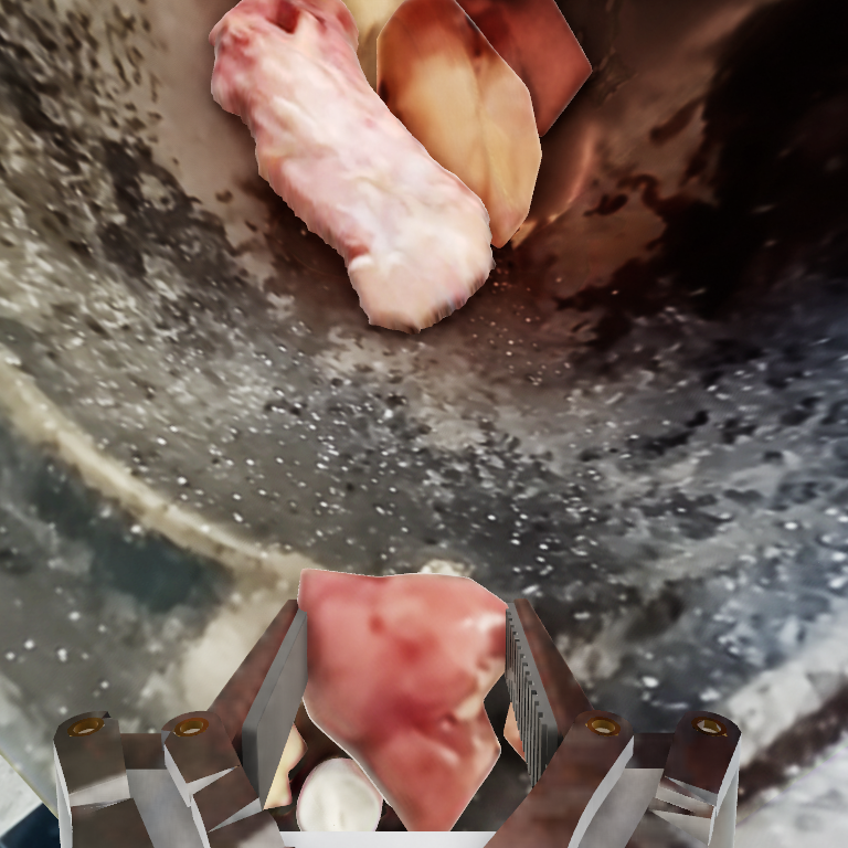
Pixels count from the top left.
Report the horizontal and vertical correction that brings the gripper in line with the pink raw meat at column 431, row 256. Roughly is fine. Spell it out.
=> right: one centimetre / up: thirteen centimetres
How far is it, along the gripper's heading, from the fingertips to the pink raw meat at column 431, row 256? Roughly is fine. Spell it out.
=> fifteen centimetres
